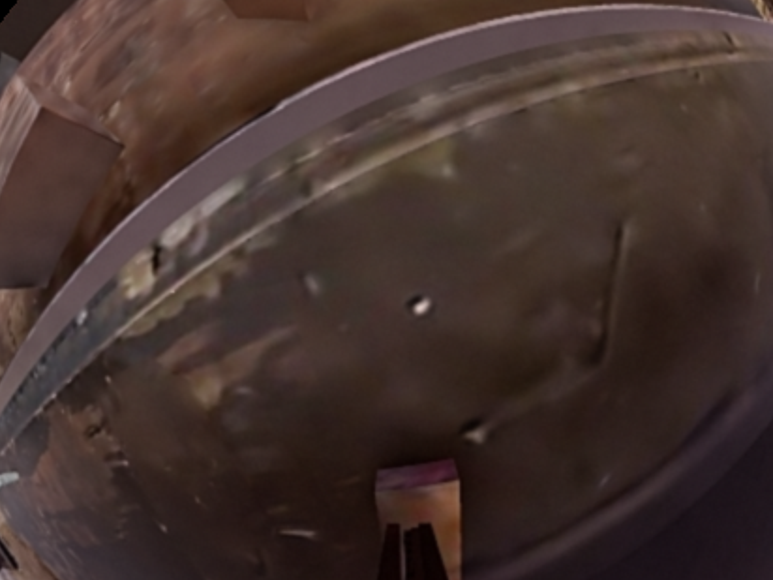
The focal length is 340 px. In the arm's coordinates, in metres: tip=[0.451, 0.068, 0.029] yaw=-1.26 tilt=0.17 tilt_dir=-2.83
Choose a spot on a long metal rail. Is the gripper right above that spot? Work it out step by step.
Long metal rail: pixel (327, 124)
Where the gripper would land: (404, 443)
Gap right in the image ≈ -0.036 m
Gap up in the image ≈ 0.151 m
Image right, in the arm's axes = (cos(yaw), sin(yaw)) = (cos(-1.26), sin(-1.26)) = (0.306, -0.952)
Image up, in the arm's axes = (-sin(yaw), cos(yaw)) = (0.952, 0.306)
Move = gap right × image right + gap up × image up = -0.036 × (0.306, -0.952) + 0.151 × (0.952, 0.306) = (0.133, 0.080) m
New position = tip + move = (0.451, 0.068) + (0.133, 0.080) = (0.584, 0.148) m
Distance to move = √(0.133² + 0.080²) = 0.155 m
Lined up (within 0.02 m)? 0.155 ≥ 0.02, so no
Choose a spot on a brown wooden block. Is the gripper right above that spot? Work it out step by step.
Brown wooden block: pixel (55, 162)
Where the gripper would land: (404, 443)
Gap right in the image ≈ -0.182 m
Gap up in the image ≈ 0.147 m
Image right, in the arm's axes = (cos(yaw), sin(yaw)) = (cos(-1.26), sin(-1.26)) = (0.306, -0.952)
Image up, in the arm's axes = (-sin(yaw), cos(yaw)) = (0.952, 0.306)
Move = gap right × image right + gap up × image up = -0.182 × (0.306, -0.952) + 0.147 × (0.952, 0.306) = (0.084, 0.218) m
New position = tip + move = (0.451, 0.068) + (0.084, 0.218) = (0.535, 0.286) m
Distance to move = √(0.084² + 0.218²) = 0.234 m
Lined up (within 0.02 m)? 0.234 ≥ 0.02, so no
